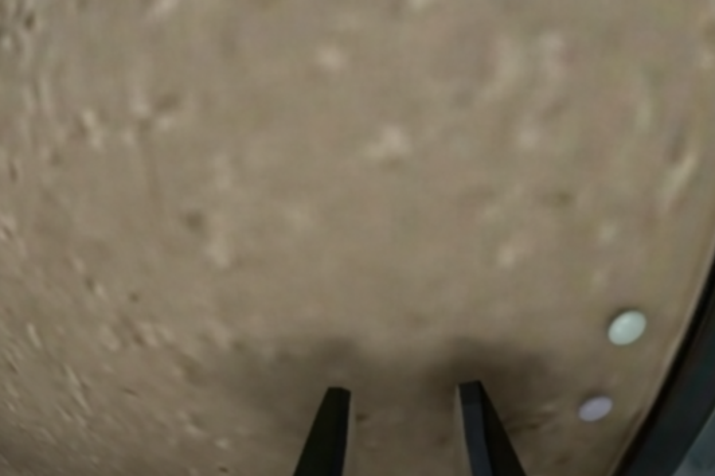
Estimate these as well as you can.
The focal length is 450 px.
Query: What's the distance to the white thumbtack @ (618, 330) from the camera position?
Result: 9.4cm
Query: What's the distance to pixel (512, 153) from the camera position?
Result: 8.0cm
Query: What's the distance to pixel (374, 328) from the camera position?
Result: 9.8cm
Query: sideways offset the white thumbtack @ (618, 330) vs gripper
Result: Right by 4.9cm
